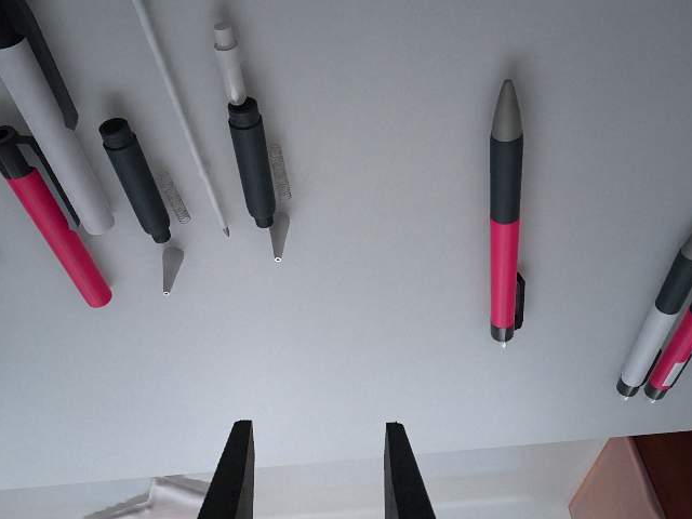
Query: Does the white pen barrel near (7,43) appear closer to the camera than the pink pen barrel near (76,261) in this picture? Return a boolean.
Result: true
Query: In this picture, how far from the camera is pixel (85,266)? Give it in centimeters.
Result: approx. 19.8 cm
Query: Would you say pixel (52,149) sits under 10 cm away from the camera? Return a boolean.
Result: false
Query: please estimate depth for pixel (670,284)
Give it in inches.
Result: approx. 9.1 in
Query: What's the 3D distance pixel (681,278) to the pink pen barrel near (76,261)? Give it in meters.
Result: approx. 0.230 m
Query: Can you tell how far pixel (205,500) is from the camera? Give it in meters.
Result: approx. 0.092 m
